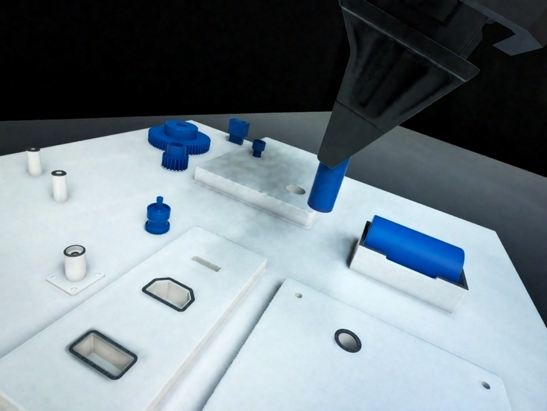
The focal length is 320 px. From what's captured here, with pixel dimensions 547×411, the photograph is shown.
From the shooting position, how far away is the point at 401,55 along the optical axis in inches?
5.26

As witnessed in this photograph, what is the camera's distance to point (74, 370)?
10.5 centimetres

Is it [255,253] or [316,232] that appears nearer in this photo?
[255,253]

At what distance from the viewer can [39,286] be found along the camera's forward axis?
0.463 feet

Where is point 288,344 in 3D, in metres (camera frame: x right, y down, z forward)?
(0.006, 0.059, 0.134)

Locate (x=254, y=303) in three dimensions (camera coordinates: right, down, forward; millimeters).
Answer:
(-10, 50, 162)

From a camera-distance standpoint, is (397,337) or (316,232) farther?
(316,232)

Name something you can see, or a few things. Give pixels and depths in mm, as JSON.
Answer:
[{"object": "blue block", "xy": [238, 135], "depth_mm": 375}]

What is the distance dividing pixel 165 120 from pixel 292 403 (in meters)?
0.388

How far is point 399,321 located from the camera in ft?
0.578

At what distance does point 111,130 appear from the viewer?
13.45 inches

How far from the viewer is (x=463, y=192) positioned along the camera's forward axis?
1.489 feet

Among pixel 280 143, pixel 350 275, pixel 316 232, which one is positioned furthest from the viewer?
pixel 280 143

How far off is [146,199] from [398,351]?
0.598ft

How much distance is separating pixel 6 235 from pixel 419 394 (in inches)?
8.20

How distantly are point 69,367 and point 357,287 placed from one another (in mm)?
149

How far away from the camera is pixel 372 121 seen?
0.147 m

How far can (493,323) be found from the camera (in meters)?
0.194
